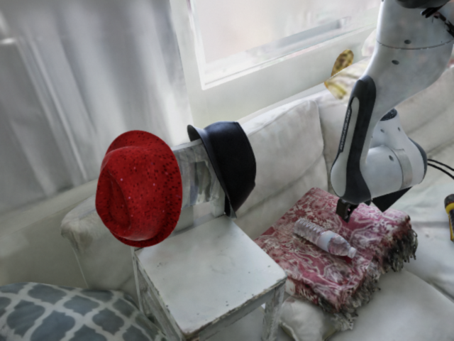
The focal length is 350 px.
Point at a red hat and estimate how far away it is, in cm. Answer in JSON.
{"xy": [139, 157], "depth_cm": 70.1}
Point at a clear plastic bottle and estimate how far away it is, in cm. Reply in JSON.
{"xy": [336, 244], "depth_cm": 99.7}
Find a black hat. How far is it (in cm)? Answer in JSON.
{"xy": [233, 174], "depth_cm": 82.1}
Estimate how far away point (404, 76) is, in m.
0.53
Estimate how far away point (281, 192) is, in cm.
123.8
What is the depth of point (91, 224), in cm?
88.2
